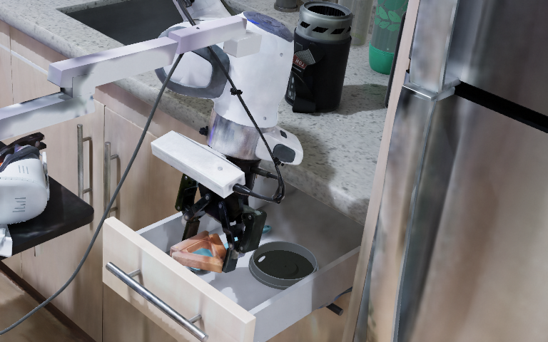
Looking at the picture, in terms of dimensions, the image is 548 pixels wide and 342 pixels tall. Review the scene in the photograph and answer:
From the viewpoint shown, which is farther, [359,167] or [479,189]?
[359,167]

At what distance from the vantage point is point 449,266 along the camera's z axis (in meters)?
0.970

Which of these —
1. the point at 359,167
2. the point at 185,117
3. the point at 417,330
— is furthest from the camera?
the point at 185,117

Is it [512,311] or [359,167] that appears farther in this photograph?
[359,167]

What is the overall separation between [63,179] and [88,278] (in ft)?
0.809

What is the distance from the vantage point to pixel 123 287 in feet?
4.038

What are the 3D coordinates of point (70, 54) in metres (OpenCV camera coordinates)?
(-0.406, -0.233, 1.658)

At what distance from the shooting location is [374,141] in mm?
1429

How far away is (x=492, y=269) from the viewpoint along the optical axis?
3.047 ft

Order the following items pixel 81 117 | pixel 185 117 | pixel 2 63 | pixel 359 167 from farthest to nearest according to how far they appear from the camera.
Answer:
pixel 2 63 → pixel 81 117 → pixel 185 117 → pixel 359 167

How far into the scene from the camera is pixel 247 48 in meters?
0.924

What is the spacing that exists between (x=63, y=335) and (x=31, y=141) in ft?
2.852

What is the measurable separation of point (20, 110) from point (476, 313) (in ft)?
1.837

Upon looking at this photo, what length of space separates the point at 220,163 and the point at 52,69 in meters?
0.337

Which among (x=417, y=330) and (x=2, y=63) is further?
(x=2, y=63)

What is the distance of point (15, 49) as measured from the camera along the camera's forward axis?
186.2 centimetres

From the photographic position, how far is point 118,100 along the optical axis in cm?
164.7

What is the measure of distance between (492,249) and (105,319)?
4.072 feet

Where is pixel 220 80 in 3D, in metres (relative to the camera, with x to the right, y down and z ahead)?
(-0.067, -0.115, 1.050)

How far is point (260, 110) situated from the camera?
1064 millimetres

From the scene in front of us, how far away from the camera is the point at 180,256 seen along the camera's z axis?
1.156 m

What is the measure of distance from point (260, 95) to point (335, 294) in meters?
0.369

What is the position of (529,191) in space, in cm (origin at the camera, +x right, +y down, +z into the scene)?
(26.6, 2.1, 86.7)
